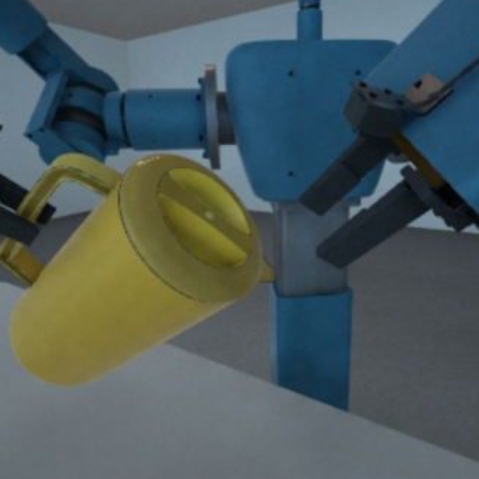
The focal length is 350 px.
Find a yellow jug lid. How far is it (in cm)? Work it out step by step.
Location: (210, 268)
Opposite edges: (130, 167), (252, 289)
Apparent size = sqrt((252 - 130)^2 + (289 - 167)^2) = 173 px
Actual size ≈ 14.0 cm
Distance from the camera = focal length * actual size / apparent size = 350 * 14.0 / 173 = 28.3 cm
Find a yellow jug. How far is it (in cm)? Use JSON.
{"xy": [130, 309], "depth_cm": 27.4}
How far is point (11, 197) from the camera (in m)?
0.310
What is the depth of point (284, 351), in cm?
64.7
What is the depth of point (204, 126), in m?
0.550
